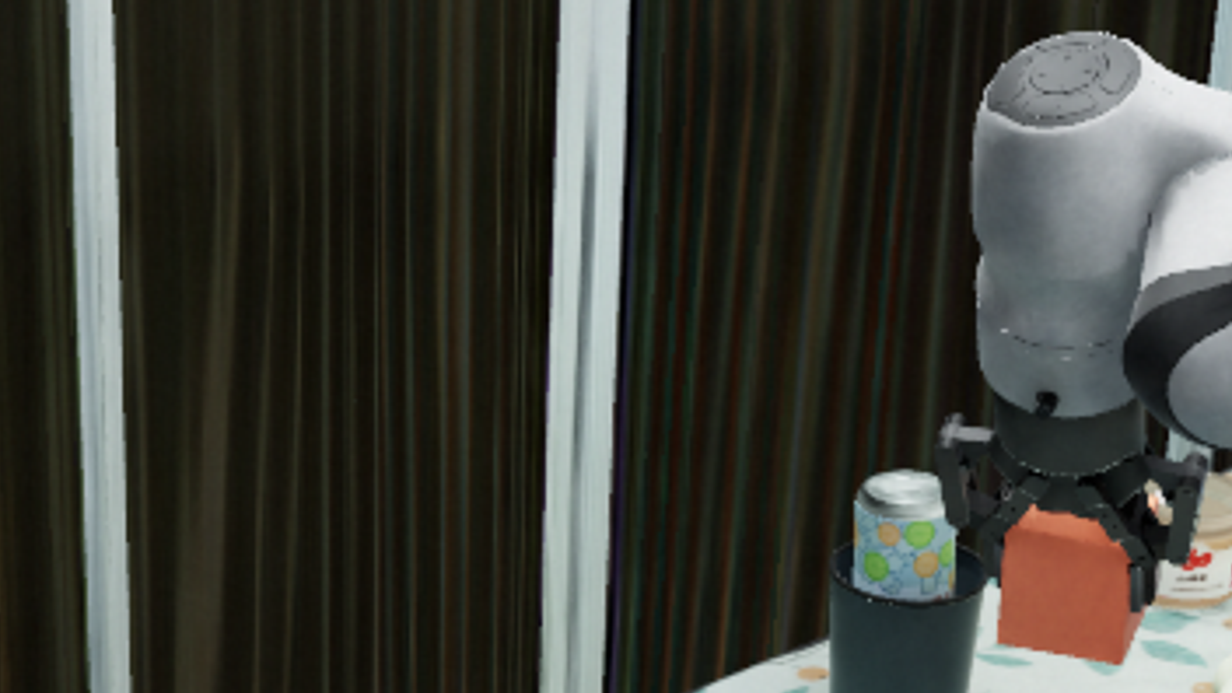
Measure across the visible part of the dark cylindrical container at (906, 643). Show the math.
Physical size ≈ 8.3 cm
Edge pixels: (830, 641), (976, 645)
Size in pixels = √((976 − 830)² + (645 − 641)²) = 146 px
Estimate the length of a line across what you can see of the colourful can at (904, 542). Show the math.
Physical size ≈ 7.4 cm
Edge pixels: (904, 473), (904, 598)
Size in pixels = 598 − 473 = 125 px
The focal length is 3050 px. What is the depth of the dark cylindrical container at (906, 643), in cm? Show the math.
Depth = focal length × physical size / size in pixels = 3050 × 8.3 / 146 = 173.4 cm
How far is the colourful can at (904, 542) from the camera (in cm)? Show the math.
Depth = focal length × physical size / size in pixels = 3050 × 7.4 / 125 = 180.6 cm
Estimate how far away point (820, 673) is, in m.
1.803
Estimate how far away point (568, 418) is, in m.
2.280
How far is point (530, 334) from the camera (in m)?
2.218
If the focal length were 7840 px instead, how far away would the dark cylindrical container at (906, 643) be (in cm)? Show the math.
Depth = focal length × physical size / size in pixels = 7840 × 8.3 / 146 = 445.7 cm
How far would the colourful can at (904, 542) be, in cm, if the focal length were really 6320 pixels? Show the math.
Depth = focal length × physical size / size in pixels = 6320 × 7.4 / 125 = 374.1 cm
